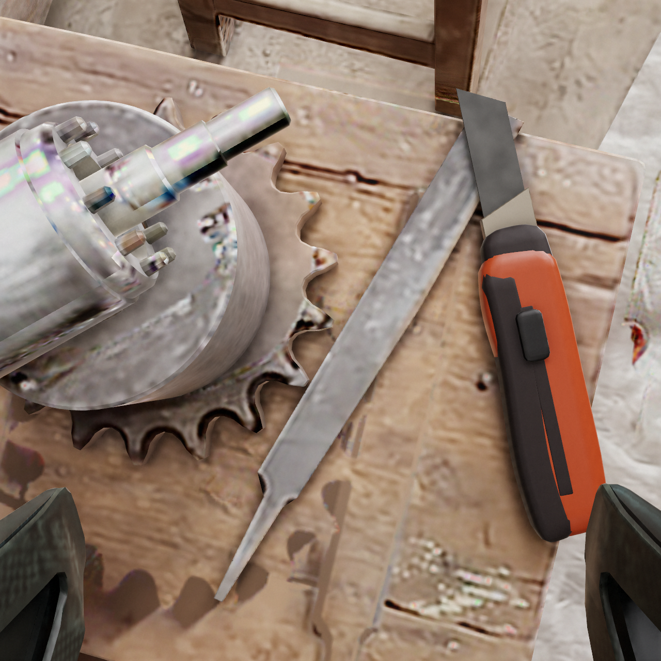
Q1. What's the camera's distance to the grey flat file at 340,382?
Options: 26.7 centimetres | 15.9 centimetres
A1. 26.7 centimetres

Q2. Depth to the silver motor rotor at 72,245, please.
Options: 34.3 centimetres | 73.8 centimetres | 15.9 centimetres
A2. 15.9 centimetres

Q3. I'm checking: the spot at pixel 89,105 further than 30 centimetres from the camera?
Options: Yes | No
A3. No

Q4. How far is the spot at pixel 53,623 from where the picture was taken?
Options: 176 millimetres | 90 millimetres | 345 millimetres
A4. 90 millimetres

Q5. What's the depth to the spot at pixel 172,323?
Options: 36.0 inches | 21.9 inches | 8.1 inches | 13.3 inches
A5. 8.1 inches

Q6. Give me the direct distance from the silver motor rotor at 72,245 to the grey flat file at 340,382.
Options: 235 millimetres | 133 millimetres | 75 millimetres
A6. 133 millimetres

